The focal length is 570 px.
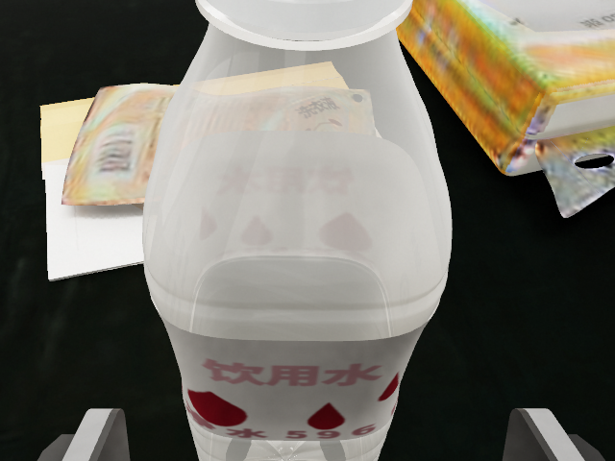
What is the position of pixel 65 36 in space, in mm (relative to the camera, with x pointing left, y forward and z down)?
(200, 464, -161)

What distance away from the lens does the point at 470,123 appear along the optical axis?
1.266 ft

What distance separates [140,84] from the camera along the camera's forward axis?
380mm

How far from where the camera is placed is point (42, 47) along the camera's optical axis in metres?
0.451

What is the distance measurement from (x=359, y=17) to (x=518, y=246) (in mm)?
283

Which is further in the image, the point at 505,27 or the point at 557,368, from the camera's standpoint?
the point at 505,27

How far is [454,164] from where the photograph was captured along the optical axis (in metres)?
0.375

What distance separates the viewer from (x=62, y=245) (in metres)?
0.313

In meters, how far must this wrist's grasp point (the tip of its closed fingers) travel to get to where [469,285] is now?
0.195

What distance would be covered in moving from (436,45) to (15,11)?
360 mm

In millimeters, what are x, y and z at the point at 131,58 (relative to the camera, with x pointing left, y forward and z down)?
(139, 446, -136)

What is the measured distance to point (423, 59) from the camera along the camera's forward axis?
1.422 ft

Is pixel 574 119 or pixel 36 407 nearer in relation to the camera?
pixel 36 407

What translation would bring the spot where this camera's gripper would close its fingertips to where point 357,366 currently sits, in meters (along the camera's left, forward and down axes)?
(-0.008, -0.020, -0.018)

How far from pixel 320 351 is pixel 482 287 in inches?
8.72

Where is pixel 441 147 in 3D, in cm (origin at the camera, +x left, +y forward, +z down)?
(-8.9, 38.6, -5.6)

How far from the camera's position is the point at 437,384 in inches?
10.63

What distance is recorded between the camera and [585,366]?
280 millimetres

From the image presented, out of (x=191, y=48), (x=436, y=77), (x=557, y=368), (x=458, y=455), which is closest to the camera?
(x=458, y=455)

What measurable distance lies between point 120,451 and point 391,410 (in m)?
0.065

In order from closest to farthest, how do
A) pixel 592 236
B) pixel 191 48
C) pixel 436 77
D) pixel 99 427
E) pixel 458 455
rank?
pixel 99 427, pixel 458 455, pixel 592 236, pixel 436 77, pixel 191 48

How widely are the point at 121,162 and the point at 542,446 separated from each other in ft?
0.901

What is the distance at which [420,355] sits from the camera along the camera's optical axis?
28.0 cm

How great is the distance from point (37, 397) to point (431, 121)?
0.981ft

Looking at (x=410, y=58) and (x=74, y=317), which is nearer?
(x=74, y=317)

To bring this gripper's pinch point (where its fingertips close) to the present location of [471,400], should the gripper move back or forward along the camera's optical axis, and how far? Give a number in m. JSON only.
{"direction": "forward", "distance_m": 0.132}

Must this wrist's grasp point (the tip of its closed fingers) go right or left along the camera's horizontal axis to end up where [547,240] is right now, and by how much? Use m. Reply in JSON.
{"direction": "right", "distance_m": 0.135}
